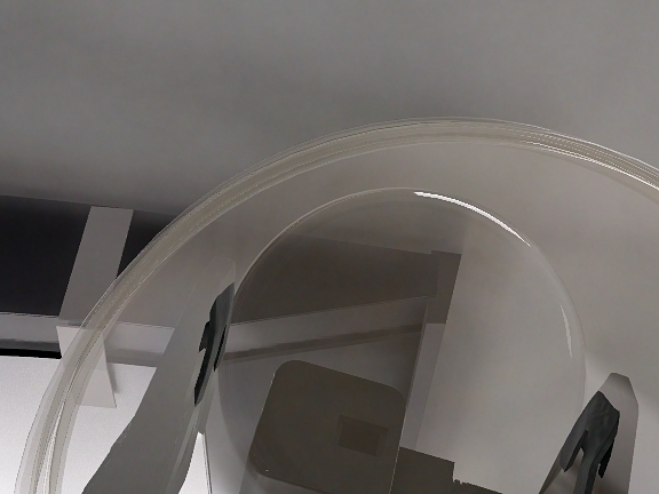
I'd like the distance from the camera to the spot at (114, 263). It's 53.4 cm away.
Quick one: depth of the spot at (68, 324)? 51.6 cm or so.
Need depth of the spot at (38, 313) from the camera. Approximately 51.2 cm.
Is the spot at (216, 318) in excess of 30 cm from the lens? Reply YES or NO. NO
